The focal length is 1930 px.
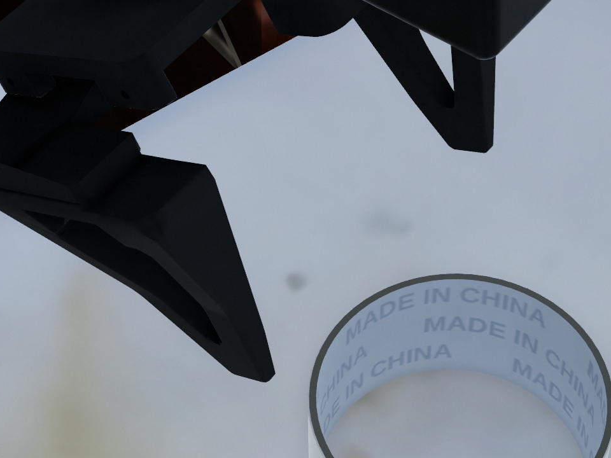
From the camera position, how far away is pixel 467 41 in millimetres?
376

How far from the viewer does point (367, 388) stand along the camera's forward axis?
0.56 metres

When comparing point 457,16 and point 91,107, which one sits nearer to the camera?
point 457,16

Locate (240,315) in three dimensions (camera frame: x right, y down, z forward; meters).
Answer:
(-0.015, 0.020, 0.453)

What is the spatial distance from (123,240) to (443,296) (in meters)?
0.13

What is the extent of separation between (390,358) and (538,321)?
47 mm

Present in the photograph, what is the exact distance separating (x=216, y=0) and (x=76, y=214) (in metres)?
0.06

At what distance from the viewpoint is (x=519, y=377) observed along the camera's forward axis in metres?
0.56

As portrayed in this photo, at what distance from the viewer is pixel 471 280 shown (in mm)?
529

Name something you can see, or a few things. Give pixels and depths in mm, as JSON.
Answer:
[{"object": "white tape ring", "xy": [419, 328], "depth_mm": 546}]

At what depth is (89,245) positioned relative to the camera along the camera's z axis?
0.46m

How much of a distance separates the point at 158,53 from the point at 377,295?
0.14 m

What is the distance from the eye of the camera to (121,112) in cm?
127.7

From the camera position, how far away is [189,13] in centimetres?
41.4

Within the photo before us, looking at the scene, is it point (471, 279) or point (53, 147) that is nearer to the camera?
point (53, 147)

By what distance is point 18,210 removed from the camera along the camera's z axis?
1.487 ft

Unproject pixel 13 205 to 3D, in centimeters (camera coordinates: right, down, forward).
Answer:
(-6.8, -0.6, 45.1)

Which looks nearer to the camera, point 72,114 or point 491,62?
point 72,114
